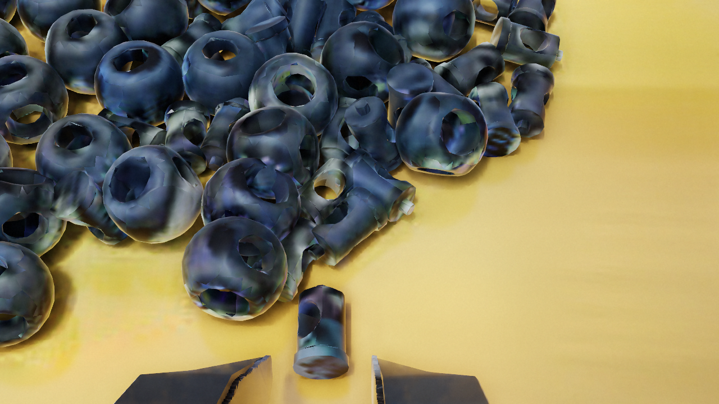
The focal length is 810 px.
From the camera, how far is the dark cylindrical component at <326, 315>? Measure in millimetres. Answer in a sentence.

In this image, the depth of the dark cylindrical component at <326, 315> is roughly 137mm.

Give an estimate of the distance between the spot at <221, 135> and the dark cylindrical component at <326, 315>. Measure in millimetres. Answer in a sentence.

The segment joining the spot at <221, 135> and the dark cylindrical component at <326, 315> has a length of 45mm.

How much distance separates the camera from the spot at <421, 146>? Measure in millimetres. Tell me briefly.

The spot at <421, 146> lies at roughly 153mm from the camera.

what is distance of the spot at <417, 9> to the camera
Measure in millimetres. Tell me briefly.

The spot at <417, 9> lies at roughly 171mm from the camera.

Give me the depth of the spot at <450, 73>. Measure in millimetres. Tell me briefly.

Measured from the camera, the spot at <450, 73> is 171mm away.

What's the distance between the spot at <417, 9> and the spot at <450, 73>? Measure in millimetres. Answer in a sentence.

Measured point to point, the spot at <417, 9> and the spot at <450, 73> are 15mm apart.

